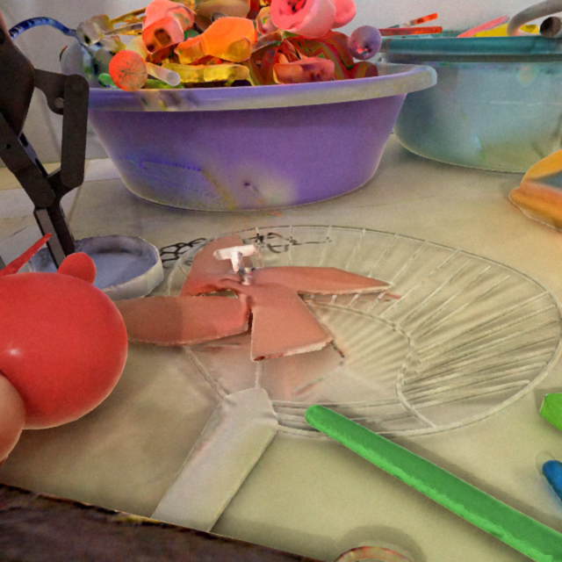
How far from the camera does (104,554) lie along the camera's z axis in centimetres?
12.8

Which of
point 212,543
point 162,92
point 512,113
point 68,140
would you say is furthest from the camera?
point 512,113

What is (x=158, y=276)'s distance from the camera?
0.917ft

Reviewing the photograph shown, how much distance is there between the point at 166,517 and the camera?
14.1 cm

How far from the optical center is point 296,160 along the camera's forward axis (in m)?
0.366

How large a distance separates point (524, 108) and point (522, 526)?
403 millimetres

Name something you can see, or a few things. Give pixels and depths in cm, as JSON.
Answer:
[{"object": "translucent hand fan", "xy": [199, 496], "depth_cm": 14.7}, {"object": "salmon-pink pinwheel", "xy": [273, 286], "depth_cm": 25.3}, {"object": "green stick", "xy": [351, 432], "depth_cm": 16.1}, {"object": "mauve ball", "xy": [367, 40], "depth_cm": 35.3}, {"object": "purple basin", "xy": [284, 125], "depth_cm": 34.1}]

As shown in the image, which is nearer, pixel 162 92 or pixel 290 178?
pixel 162 92

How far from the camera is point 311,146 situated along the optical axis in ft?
1.186

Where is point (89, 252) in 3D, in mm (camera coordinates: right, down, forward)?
(-133, -20, 322)

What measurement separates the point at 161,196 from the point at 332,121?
15.9cm

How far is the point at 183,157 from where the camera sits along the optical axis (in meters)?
0.361

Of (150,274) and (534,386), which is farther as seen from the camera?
(150,274)

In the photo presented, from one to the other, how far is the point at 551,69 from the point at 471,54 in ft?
0.223

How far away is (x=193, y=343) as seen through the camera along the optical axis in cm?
22.0

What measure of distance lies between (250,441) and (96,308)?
0.073 meters

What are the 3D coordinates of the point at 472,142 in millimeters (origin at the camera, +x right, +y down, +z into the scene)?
(193, -139, 467)

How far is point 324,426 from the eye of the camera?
0.166m
